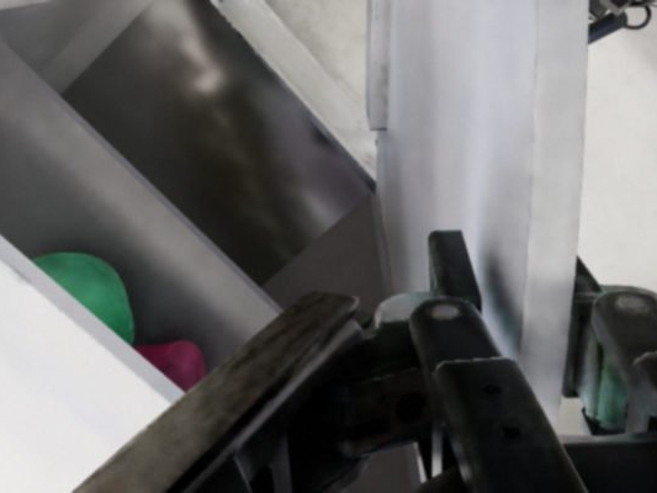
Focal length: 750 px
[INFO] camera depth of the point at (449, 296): 13.0 cm
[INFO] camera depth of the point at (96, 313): 32.0 cm
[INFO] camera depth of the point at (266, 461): 10.2 cm
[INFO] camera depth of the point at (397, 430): 12.5 cm
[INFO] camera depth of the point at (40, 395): 20.2 cm
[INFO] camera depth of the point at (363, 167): 66.2 cm
